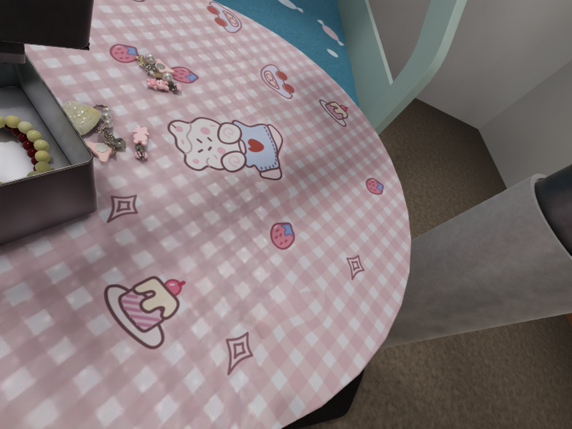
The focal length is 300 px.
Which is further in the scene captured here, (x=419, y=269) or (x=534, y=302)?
(x=419, y=269)

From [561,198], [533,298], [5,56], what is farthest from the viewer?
[533,298]

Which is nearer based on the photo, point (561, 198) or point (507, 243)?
point (561, 198)

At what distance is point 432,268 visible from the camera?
46.4 centimetres

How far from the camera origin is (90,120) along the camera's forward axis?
0.904 feet

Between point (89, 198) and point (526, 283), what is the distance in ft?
1.565

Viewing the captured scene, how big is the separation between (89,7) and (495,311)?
53.1 centimetres

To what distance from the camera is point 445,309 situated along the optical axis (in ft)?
1.504

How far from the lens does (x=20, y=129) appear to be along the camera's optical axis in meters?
0.237

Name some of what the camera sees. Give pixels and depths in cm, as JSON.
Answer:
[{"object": "pink triangle charm", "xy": [162, 69], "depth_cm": 35.2}, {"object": "pale yellow bead bracelet", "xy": [42, 146], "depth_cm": 23.8}]

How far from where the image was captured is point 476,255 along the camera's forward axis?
1.335ft

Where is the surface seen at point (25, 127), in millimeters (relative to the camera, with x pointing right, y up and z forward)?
(-208, 69, 237)

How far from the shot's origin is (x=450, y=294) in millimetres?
443

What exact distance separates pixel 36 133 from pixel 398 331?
58.6 cm

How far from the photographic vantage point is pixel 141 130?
29.7 centimetres

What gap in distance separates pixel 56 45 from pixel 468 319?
55.1cm

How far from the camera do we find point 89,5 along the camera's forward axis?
6.37 inches

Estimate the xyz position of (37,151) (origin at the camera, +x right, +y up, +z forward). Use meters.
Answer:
(-0.196, 0.050, 0.234)
